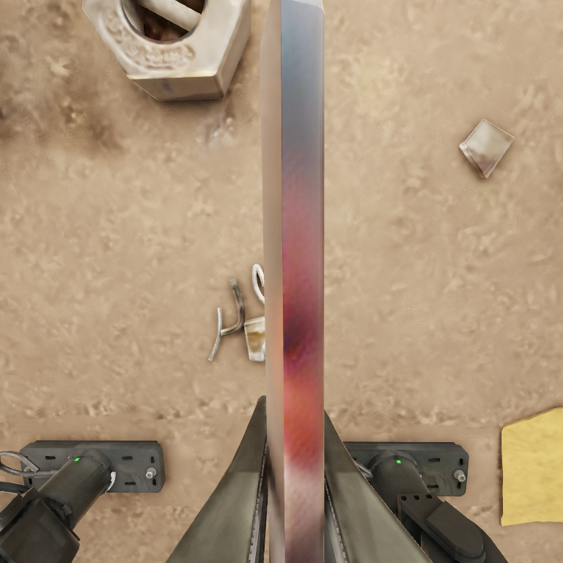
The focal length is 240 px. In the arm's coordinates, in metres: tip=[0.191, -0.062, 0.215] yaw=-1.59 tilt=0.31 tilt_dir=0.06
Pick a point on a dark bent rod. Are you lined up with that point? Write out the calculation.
Dark bent rod: at (226, 330)
Spot straight below the gripper: (288, 296)
Offset right in the image ≈ -0.080 m
Offset up in the image ≈ -0.045 m
Image right, in the arm's axes = (cos(yaw), sin(yaw)) = (cos(-1.59), sin(-1.59)) = (-0.019, -1.000)
Image up, in the arm's axes = (-sin(yaw), cos(yaw)) = (1.000, -0.019)
Move = offset right × image right + offset up × image up = -0.080 × (-0.019, -1.000) + (-0.045) × (1.000, -0.019) = (-0.043, 0.081) m
New position = tip + move = (0.191, -0.062) + (-0.043, 0.081) = (0.148, 0.019) m
Distance to move = √((-0.043)² + 0.081²) = 0.092 m
Lined up (within 0.02 m)? 0.092 ≥ 0.02, so no
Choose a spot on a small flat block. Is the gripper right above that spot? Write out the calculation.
Small flat block: at (483, 146)
Spot straight below the gripper: (288, 296)
Offset right in the image ≈ 0.227 m
Offset up in the image ≈ 0.179 m
Image right, in the arm's axes = (cos(yaw), sin(yaw)) = (cos(-1.59), sin(-1.59)) = (-0.019, -1.000)
Image up, in the arm's axes = (-sin(yaw), cos(yaw)) = (1.000, -0.019)
Move = offset right × image right + offset up × image up = 0.227 × (-0.019, -1.000) + 0.179 × (1.000, -0.019) = (0.175, -0.230) m
New position = tip + move = (0.191, -0.062) + (0.175, -0.230) = (0.366, -0.292) m
Distance to move = √(0.175² + (-0.230)²) = 0.289 m
Lined up (within 0.02 m)? 0.289 ≥ 0.02, so no
